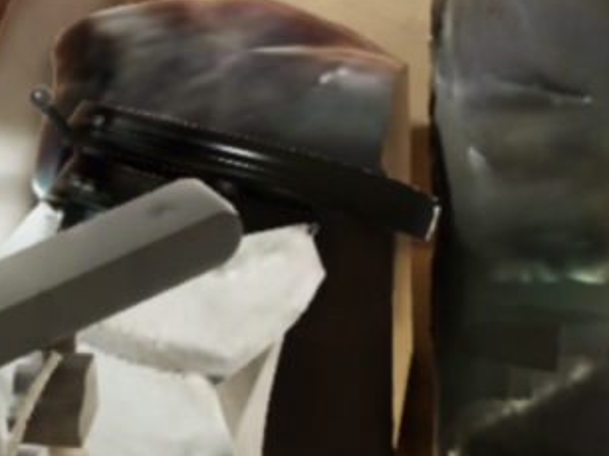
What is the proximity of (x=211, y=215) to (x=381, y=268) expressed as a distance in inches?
33.46

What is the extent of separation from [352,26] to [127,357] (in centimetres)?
38.6

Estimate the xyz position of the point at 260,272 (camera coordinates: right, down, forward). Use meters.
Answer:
(-0.027, 0.028, 2.163)

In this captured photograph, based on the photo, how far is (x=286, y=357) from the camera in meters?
2.319

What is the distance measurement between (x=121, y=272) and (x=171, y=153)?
0.868m

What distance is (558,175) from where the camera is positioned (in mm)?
2262

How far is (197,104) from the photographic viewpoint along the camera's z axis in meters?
2.296

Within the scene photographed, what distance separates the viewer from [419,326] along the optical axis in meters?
2.546

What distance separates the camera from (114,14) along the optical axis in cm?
240.6

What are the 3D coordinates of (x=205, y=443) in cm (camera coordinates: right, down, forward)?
(-6.4, 13.8, 223.0)

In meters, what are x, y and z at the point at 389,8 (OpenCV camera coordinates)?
(0.060, -0.155, 2.459)

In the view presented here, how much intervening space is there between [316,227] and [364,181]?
7.7cm

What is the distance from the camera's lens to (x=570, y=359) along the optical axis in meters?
2.265

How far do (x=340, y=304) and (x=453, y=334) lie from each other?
0.261 ft

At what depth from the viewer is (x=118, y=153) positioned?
7.454ft

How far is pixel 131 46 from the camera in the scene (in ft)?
7.744

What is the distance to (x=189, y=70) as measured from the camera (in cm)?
232.3
